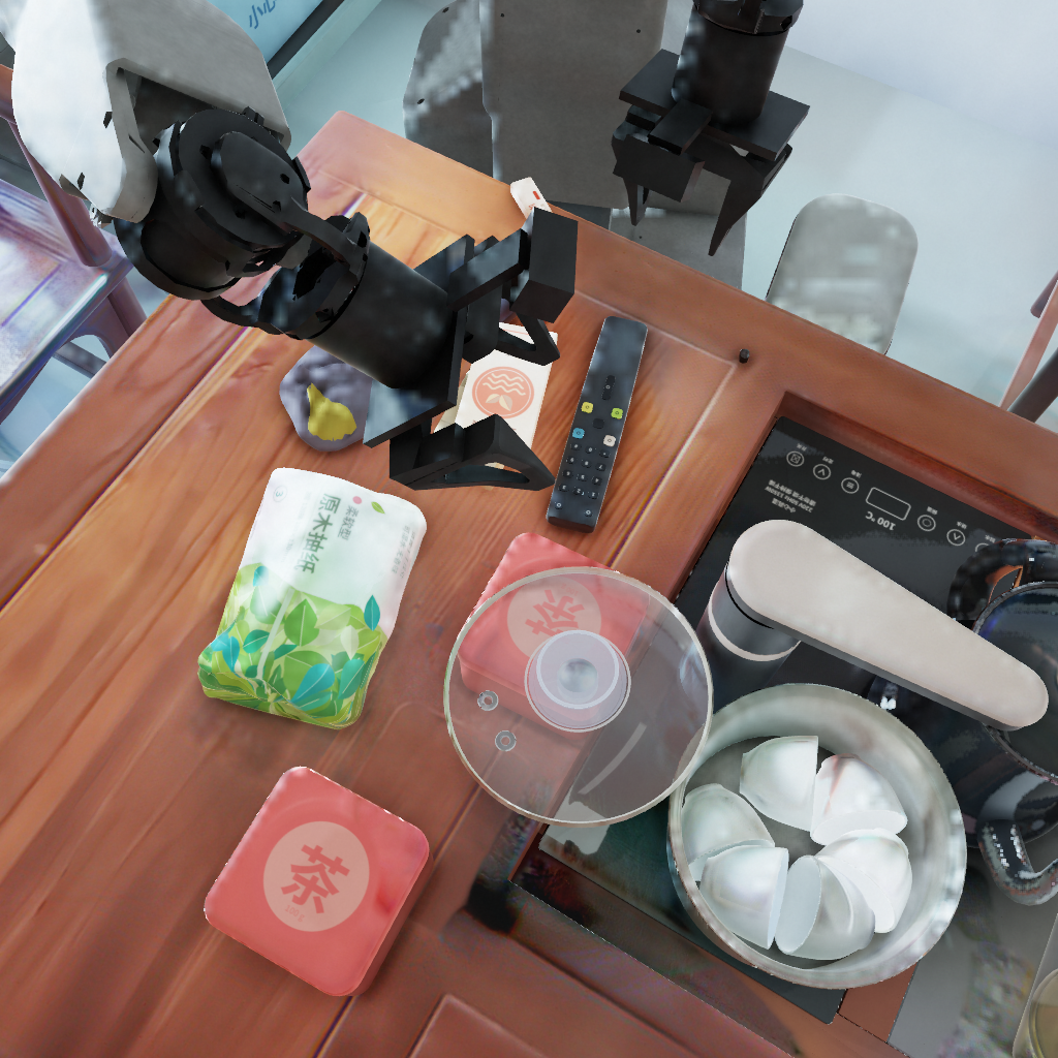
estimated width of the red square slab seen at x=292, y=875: 0.095 metres
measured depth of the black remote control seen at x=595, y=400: 0.753 metres
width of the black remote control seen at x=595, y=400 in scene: 0.037 metres
